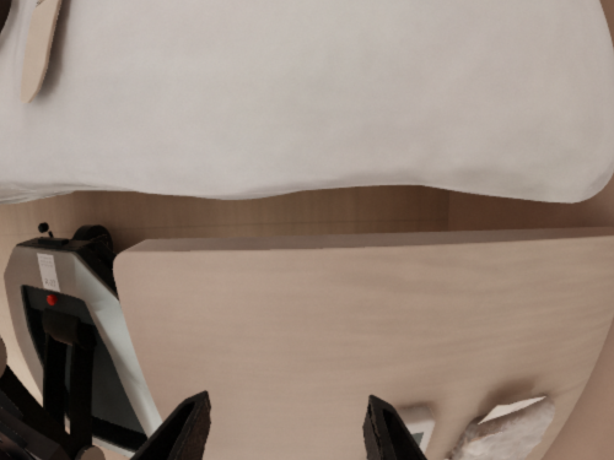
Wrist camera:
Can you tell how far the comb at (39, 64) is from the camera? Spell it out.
Four inches
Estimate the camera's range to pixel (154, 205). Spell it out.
Twenty-seven inches
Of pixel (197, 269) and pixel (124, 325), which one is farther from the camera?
Pixel (124, 325)
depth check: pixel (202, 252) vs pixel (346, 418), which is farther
Pixel (346, 418)
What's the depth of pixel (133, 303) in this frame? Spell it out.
Eight inches
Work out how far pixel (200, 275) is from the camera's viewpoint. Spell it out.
Seven inches
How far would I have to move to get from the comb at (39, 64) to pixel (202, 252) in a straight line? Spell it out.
Six inches
